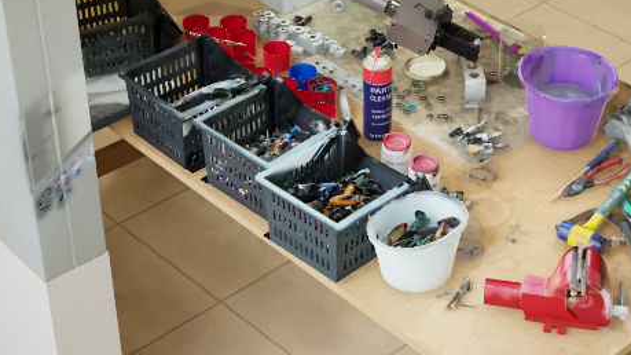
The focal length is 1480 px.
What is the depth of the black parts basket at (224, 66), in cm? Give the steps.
True size ≈ 23.4 cm
Edge pixels: (145, 140), (218, 44)
Apparent size = √((218 − 145)² + (140 − 44)²) = 121 px
Depth = focal length × true size / apparent size = 1480 × 23.4 / 121 = 286.2 cm
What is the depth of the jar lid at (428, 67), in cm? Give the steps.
True size ≈ 8.1 cm
Edge pixels: (404, 67), (445, 67)
Apparent size = 445 − 404 = 41 px
Depth = focal length × true size / apparent size = 1480 × 8.1 / 41 = 292.4 cm
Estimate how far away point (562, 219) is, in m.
2.519
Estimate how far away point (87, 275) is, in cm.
273.5
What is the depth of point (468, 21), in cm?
306.5
